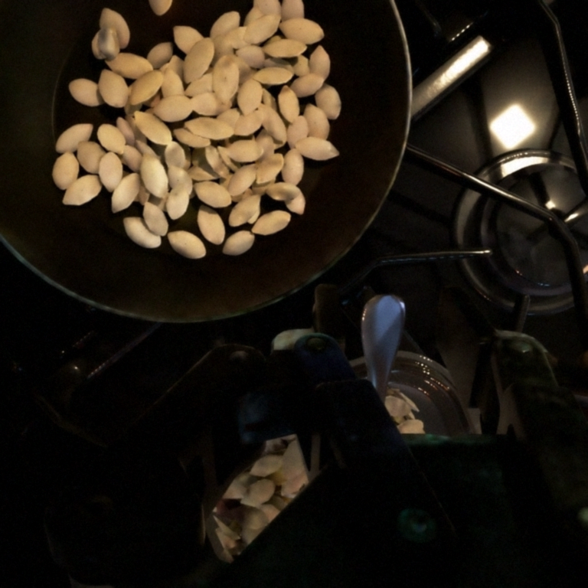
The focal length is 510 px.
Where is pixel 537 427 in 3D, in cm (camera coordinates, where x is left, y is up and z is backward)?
(-4.3, -2.3, -9.0)

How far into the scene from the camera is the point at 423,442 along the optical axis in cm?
9.7

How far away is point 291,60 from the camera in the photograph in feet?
0.832

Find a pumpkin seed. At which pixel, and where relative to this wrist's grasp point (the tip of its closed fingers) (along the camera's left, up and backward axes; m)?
(138, 232), offset (0.107, 0.037, -0.083)

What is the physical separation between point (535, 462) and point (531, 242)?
23.6 centimetres

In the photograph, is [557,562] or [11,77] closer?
[557,562]

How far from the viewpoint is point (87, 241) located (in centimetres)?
24.8

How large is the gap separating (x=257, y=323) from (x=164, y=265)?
0.086 m

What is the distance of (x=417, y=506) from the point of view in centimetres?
7.4

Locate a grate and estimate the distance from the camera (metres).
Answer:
(424,96), 0.294 metres

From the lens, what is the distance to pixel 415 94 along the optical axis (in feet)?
0.962

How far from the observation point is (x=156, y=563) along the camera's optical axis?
2.98 inches

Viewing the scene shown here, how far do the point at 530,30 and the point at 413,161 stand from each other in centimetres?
9.7

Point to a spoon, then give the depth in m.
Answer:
(380, 318), 0.179 m

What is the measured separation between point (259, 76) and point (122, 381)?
19.8 centimetres

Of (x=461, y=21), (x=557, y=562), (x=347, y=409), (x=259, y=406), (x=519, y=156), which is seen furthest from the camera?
(x=519, y=156)

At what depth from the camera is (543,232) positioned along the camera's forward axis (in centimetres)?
29.2

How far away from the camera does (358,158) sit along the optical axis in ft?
0.813

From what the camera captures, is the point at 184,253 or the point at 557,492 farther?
the point at 184,253

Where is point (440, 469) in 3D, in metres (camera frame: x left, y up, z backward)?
(-0.026, -0.031, -0.090)

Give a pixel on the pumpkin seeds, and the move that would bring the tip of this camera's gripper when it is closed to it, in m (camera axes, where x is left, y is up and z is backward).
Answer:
(241,53), offset (0.055, 0.122, -0.076)
